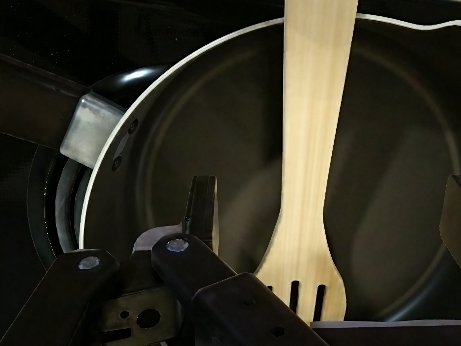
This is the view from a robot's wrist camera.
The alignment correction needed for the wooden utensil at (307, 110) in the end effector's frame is 0.001 m left and 0.012 m up.
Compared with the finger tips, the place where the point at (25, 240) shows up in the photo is lower.
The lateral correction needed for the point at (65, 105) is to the left.
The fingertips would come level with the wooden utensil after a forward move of 0.052 m.
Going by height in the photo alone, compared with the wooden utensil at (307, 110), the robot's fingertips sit lower.
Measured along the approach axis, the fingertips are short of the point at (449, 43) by 0.059 m.
